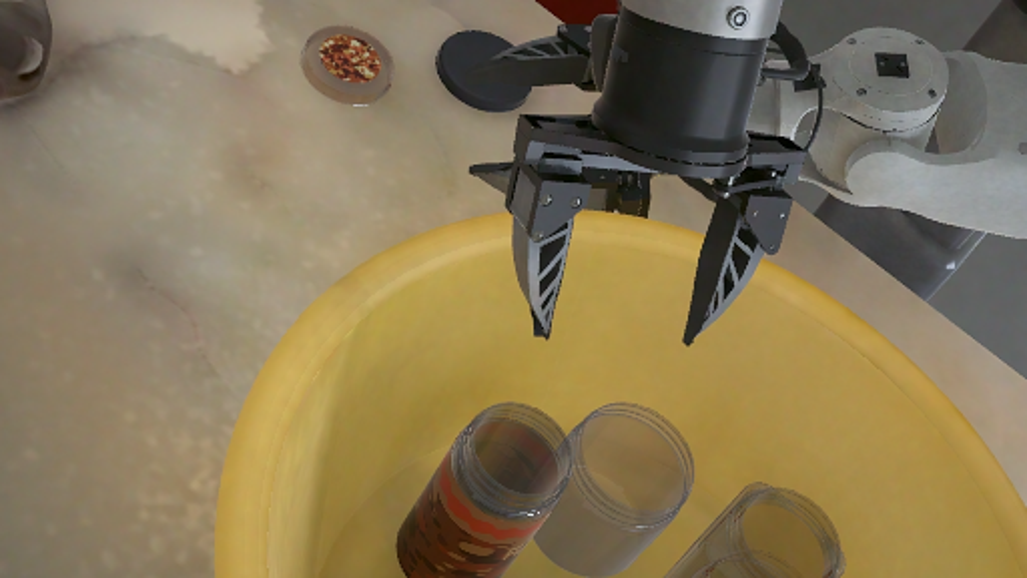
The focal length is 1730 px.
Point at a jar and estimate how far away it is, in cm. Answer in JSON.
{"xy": [502, 460], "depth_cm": 97.1}
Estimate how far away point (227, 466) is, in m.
0.832
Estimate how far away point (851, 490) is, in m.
1.046
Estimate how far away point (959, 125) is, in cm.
113.7
